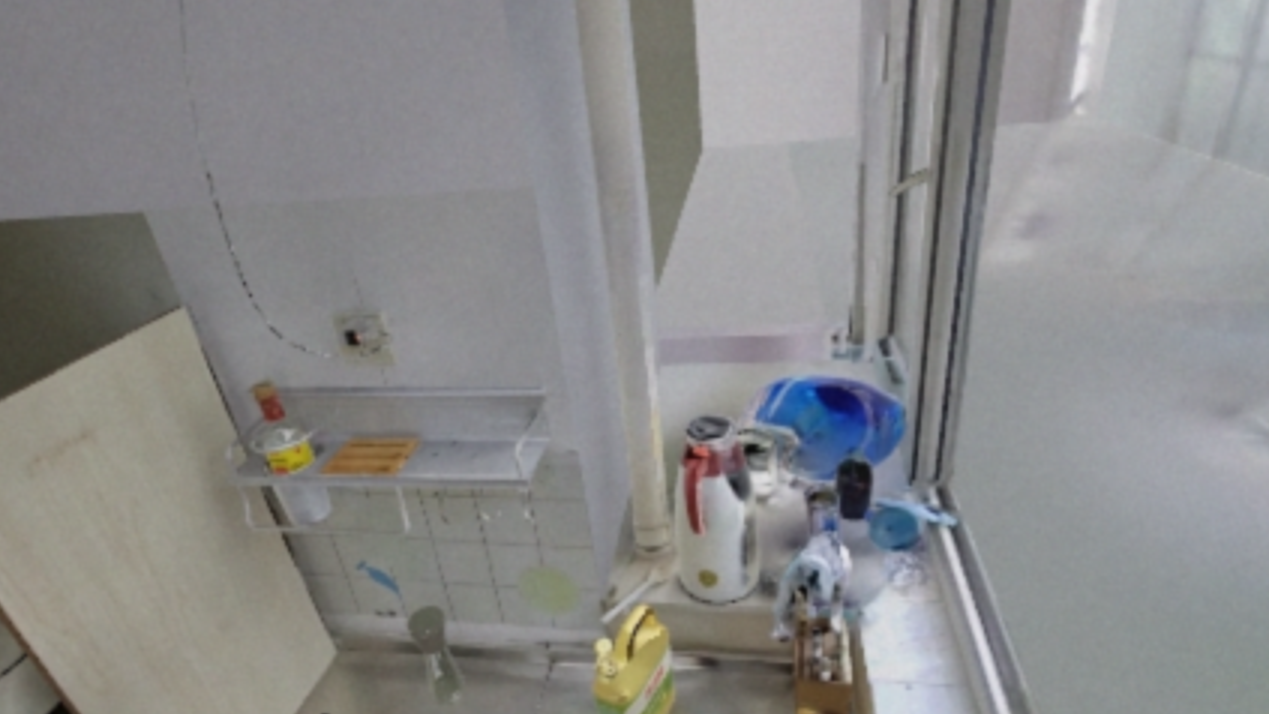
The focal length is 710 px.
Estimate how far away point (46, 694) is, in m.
1.17
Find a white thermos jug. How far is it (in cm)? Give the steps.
Pixel: (721, 487)
Edge pixels: (675, 522), (759, 522)
Apparent span = 759 - 675 = 84 px
Physical span: about 13.9 cm
Distance = focal length * physical span / apparent span = 710 * 13.9 / 84 = 117.5 cm
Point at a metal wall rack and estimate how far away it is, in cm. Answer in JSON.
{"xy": [448, 454], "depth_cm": 110.4}
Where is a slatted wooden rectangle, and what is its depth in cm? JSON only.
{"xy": [367, 457], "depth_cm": 110.7}
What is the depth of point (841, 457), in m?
1.43
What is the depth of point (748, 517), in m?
1.18
